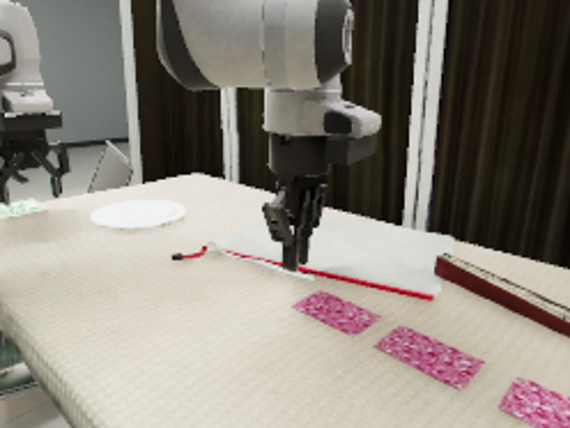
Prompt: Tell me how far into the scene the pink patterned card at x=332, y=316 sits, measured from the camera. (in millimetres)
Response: Around 484 mm

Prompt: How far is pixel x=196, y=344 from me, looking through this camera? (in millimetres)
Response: Around 428 mm

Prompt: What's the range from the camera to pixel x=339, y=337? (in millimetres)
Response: Around 452 mm

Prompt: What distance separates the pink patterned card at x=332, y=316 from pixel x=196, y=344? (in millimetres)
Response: Around 151 mm

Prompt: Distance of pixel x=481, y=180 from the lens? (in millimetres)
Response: Around 893 mm

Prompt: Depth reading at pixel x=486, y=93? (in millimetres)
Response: Around 852 mm

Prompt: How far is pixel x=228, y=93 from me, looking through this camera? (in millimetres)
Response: Around 1108 mm

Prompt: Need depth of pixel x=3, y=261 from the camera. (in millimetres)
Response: Around 587 mm

